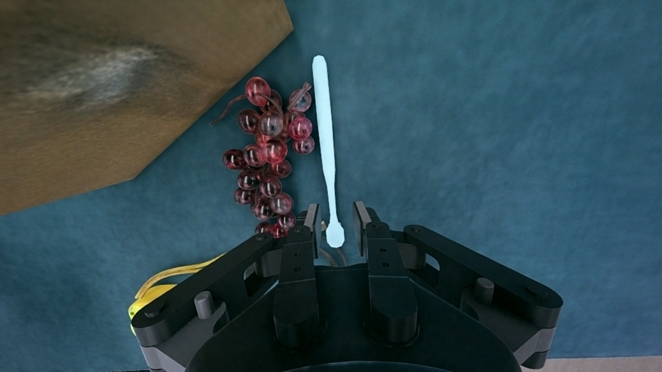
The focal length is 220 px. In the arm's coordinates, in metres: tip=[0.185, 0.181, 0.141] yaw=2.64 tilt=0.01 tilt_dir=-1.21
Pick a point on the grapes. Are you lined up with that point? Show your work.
Grapes: pixel (253, 181)
Where the gripper would land: (335, 186)
Offset right in the image ≈ -0.067 m
Offset up in the image ≈ 0.023 m
Image right, in the arm's axes = (cos(yaw), sin(yaw)) = (cos(2.64), sin(2.64)) = (-0.877, 0.481)
Image up, in the arm's axes = (-sin(yaw), cos(yaw)) = (-0.481, -0.877)
Move = offset right × image right + offset up × image up = -0.067 × (-0.877, 0.481) + 0.023 × (-0.481, -0.877) = (0.048, -0.052) m
New position = tip + move = (0.185, 0.181) + (0.048, -0.052) = (0.233, 0.129) m
Length of the move = √(0.048² + (-0.052)²) = 0.071 m
Lined up (within 0.02 m)? 0.071 ≥ 0.02, so no
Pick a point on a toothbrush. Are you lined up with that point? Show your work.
Toothbrush: pixel (320, 76)
Where the gripper would land: (335, 186)
Offset right in the image ≈ -0.008 m
Offset up in the image ≈ 0.106 m
Image right, in the arm's axes = (cos(yaw), sin(yaw)) = (cos(2.64), sin(2.64)) = (-0.877, 0.481)
Image up, in the arm's axes = (-sin(yaw), cos(yaw)) = (-0.481, -0.877)
Move = offset right × image right + offset up × image up = -0.008 × (-0.877, 0.481) + 0.106 × (-0.481, -0.877) = (-0.044, -0.097) m
New position = tip + move = (0.185, 0.181) + (-0.044, -0.097) = (0.141, 0.084) m
Length of the move = √((-0.044)² + (-0.097)²) = 0.107 m
Lined up (within 0.02 m)? 0.107 ≥ 0.02, so no
